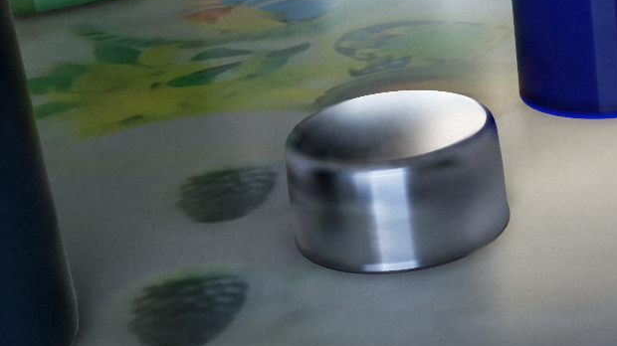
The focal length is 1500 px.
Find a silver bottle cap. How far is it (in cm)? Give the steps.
Position in the image: (380, 196)
Endpoints: (289, 197), (503, 166)
Span in the image = sqrt((503 - 289)^2 + (197 - 166)^2) = 216 px
Physical span ≈ 6.7 cm
Distance = focal length * physical span / span in the image = 1500 * 6.7 / 216 = 46.5 cm
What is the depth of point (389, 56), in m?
0.65
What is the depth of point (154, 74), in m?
0.67
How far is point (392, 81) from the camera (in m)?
0.62
